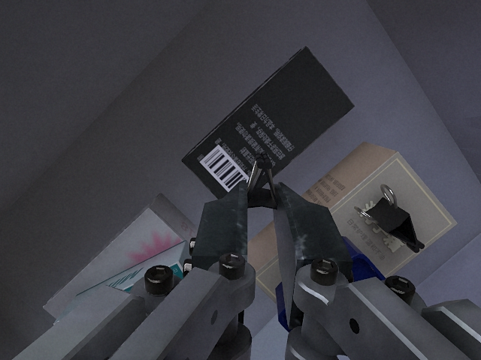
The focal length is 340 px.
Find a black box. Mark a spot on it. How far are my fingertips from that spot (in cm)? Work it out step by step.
Where the fingertips would meet: at (259, 186), depth: about 13.6 cm
Black box: at (294, 93), depth: about 16.1 cm
Forward = object depth - fingertip depth = 16.1 - 13.6 = 2.5 cm
Right of the fingertips: about 1.8 cm
Down from the fingertips: about -4.3 cm
Straight-line distance = sqrt(forward^2 + right^2 + down^2) = sqrt(2.5^2 + 1.8^2 + (-4.3)^2) = 5.3 cm
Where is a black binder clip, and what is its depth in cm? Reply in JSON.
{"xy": [261, 166], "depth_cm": 11.2}
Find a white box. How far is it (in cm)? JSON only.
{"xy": [164, 219], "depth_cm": 18.1}
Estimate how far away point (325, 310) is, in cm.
6.1
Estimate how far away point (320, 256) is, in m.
0.076
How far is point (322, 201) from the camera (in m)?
0.178
